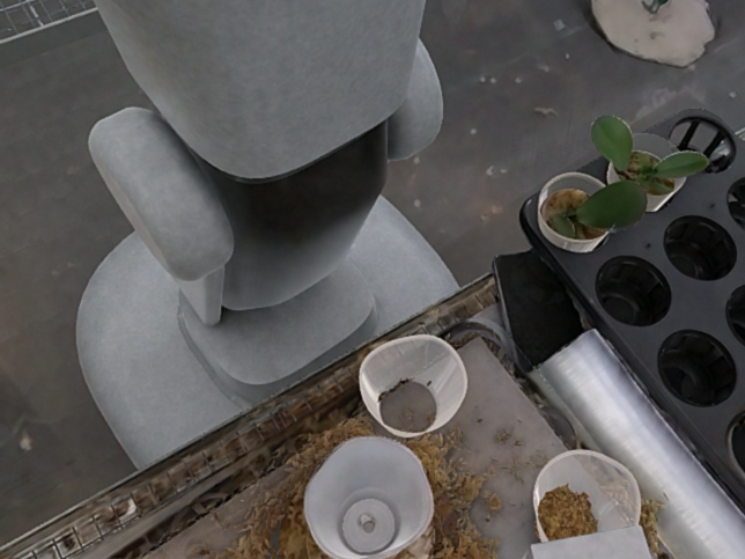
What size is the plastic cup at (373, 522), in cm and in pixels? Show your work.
Actual size ≈ 3.7 cm
Edge pixels: (344, 537), (392, 513)
Size in pixels = √((392 − 344)² + (537 − 513)²) = 54 px
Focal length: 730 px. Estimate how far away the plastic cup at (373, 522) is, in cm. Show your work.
Depth = focal length × actual size / size in pixels = 730 × 3.7 / 54 = 50.0 cm
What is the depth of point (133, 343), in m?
1.055
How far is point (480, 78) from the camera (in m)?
1.707
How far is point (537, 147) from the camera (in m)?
1.626
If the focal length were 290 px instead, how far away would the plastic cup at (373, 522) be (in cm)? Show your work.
Depth = focal length × actual size / size in pixels = 290 × 3.7 / 54 = 19.9 cm
